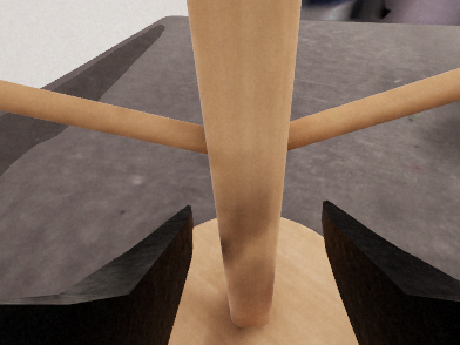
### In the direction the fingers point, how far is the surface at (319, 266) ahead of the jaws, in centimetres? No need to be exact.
Something like 4cm.

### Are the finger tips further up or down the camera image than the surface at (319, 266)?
In the camera image, the finger tips appear further up.

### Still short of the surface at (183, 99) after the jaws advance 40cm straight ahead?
No

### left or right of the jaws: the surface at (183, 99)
Left, I think.

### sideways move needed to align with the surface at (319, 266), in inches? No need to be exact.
Should be 2in to the right.

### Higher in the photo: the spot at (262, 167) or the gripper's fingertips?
The spot at (262, 167) is higher in the photo.

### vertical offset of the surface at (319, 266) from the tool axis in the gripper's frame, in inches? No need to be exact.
The gripper should go 3in down.

